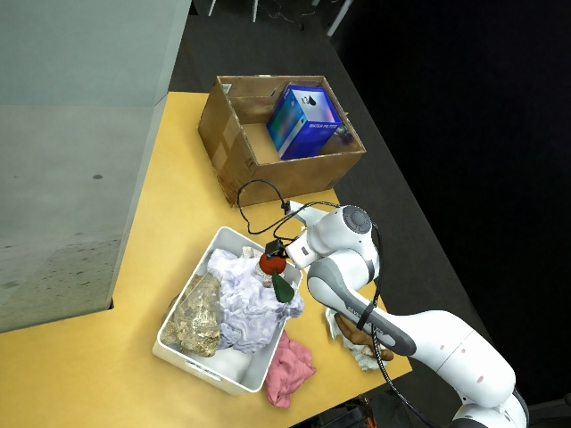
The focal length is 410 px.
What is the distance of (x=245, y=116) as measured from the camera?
159.7cm

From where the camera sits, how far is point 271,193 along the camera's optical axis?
4.744ft

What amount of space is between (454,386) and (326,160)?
2.769 ft

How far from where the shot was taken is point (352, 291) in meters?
0.811

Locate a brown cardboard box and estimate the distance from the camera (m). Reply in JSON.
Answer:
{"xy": [252, 104], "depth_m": 1.547}

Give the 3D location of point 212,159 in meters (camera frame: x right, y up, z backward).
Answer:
(-0.263, 0.198, -1.470)

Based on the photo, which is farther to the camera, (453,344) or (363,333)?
(363,333)

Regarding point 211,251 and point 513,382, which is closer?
point 513,382

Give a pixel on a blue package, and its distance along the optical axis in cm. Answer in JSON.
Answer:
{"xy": [305, 119], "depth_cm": 144.8}

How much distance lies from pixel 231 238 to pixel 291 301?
0.262 m

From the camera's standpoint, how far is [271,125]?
1.650 meters

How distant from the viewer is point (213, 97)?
1.377m

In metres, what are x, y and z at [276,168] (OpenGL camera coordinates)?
(-0.030, 0.144, -1.297)

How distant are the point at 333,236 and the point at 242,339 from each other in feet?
1.471

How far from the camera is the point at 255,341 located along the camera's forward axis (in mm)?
1094

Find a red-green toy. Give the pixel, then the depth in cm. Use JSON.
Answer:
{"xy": [285, 288], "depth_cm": 114.3}

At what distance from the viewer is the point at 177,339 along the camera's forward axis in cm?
108.9

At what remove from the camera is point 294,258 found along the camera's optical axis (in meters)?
0.935

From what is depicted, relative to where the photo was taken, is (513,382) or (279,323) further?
(279,323)

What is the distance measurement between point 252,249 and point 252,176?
9.00 inches
